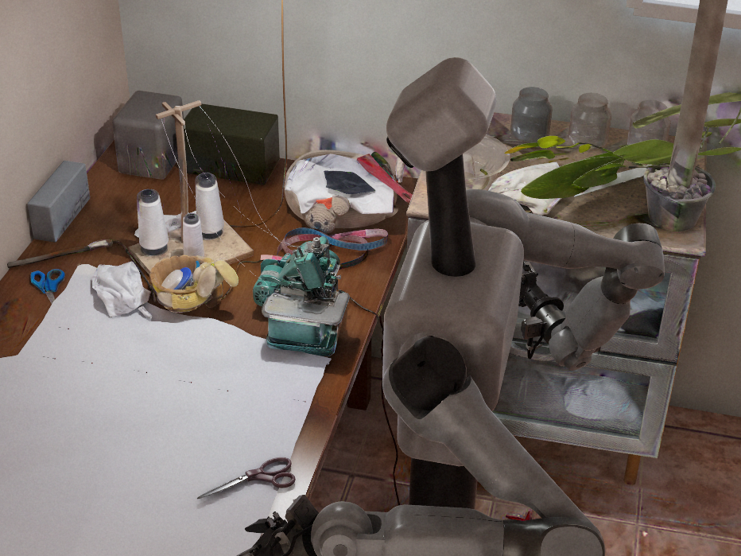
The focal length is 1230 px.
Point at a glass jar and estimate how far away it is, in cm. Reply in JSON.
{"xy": [585, 118], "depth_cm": 314.4}
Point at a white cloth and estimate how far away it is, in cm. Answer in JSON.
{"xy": [308, 188], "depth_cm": 310.8}
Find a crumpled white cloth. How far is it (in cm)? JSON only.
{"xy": [114, 285], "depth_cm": 286.9}
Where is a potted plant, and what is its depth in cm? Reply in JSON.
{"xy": [671, 200], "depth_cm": 284.0}
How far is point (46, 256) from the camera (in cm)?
298.9
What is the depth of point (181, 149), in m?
2.880
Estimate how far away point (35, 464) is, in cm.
245.3
